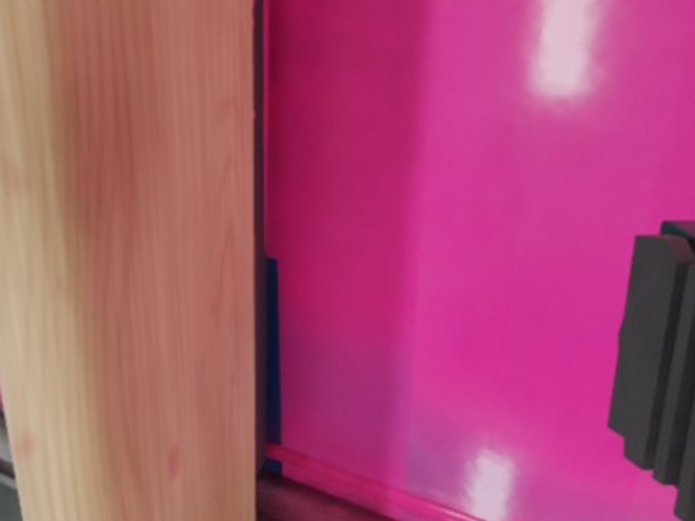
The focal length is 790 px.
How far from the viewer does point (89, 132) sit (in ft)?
0.40

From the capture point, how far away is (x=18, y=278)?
0.12 metres

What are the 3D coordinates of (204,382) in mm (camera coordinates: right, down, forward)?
(-36, 30, 192)

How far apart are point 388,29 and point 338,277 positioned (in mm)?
77

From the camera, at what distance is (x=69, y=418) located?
138 mm

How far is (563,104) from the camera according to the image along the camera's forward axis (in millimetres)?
193

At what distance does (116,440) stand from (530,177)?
0.12 meters

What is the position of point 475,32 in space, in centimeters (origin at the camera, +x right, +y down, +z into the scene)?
(3.0, -5.6, 19.5)

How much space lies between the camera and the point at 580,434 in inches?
9.02

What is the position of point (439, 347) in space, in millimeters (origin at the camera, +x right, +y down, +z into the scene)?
(26, 25, 238)

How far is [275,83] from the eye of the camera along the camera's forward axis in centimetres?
22.4

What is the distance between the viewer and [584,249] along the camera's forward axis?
0.21m

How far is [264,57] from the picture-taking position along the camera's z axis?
0.22 m

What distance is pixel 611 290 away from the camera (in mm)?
208
